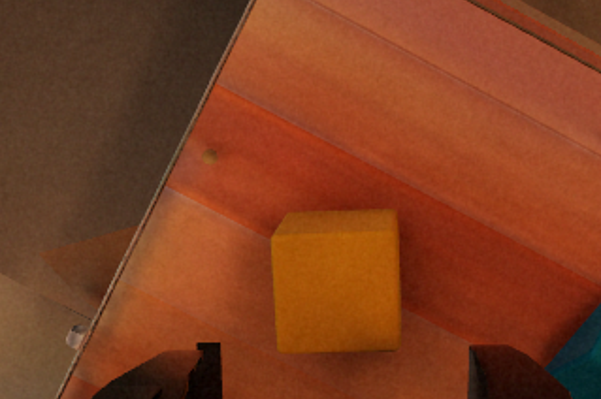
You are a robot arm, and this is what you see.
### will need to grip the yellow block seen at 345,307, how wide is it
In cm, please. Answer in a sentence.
A grasp on the yellow block seen at 345,307 requires a jaw opening of about 2.9 cm.

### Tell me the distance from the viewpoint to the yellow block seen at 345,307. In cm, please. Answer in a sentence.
Along the camera's viewing axis, the yellow block seen at 345,307 is 20.9 cm out.

